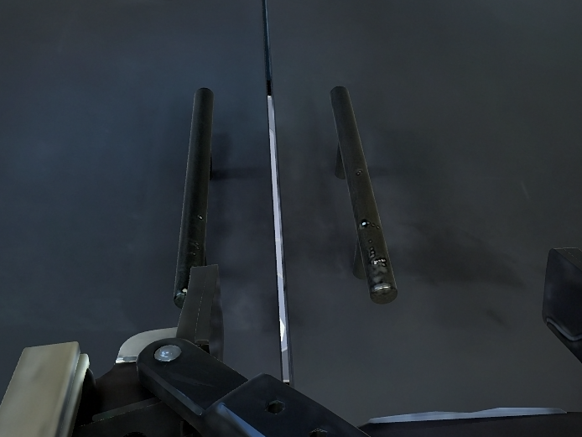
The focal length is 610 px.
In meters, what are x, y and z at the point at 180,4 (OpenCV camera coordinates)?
(-0.093, -0.181, 0.517)

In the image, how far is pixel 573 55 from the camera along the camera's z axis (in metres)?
0.465

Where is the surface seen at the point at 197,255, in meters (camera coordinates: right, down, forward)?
(-0.039, 0.015, 0.256)

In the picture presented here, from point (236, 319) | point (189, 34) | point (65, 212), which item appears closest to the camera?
point (236, 319)

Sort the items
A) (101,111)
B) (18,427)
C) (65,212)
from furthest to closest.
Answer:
(101,111) → (65,212) → (18,427)

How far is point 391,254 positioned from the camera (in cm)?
30.6

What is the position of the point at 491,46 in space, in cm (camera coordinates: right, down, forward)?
(15.4, -13.2, 47.3)

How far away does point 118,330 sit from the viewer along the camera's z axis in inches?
10.54

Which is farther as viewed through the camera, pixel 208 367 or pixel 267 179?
pixel 267 179

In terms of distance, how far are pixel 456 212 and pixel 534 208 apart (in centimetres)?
4.4

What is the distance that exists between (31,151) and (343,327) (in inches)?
8.57

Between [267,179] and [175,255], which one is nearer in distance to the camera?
[175,255]

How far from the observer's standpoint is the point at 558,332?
156 millimetres

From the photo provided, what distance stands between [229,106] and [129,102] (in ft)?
0.217

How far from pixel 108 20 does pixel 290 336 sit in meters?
0.342

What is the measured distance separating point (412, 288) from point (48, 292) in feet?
0.558

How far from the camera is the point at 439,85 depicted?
429 millimetres

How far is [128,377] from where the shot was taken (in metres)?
0.115

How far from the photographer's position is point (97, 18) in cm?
49.5

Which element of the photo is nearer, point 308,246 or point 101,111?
point 308,246

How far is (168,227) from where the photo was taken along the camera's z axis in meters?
0.316

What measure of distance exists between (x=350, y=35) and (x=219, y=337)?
1.262 ft

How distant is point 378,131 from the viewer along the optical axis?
38.5 cm
